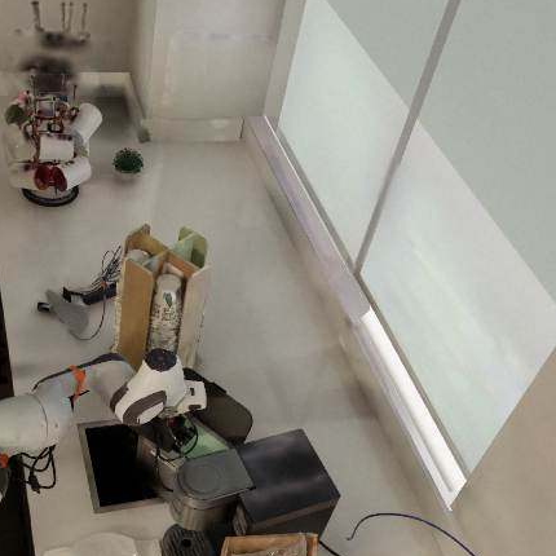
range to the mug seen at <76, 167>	274 cm
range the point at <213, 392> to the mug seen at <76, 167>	118 cm
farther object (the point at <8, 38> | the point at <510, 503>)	the point at <8, 38>
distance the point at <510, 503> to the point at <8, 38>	253 cm
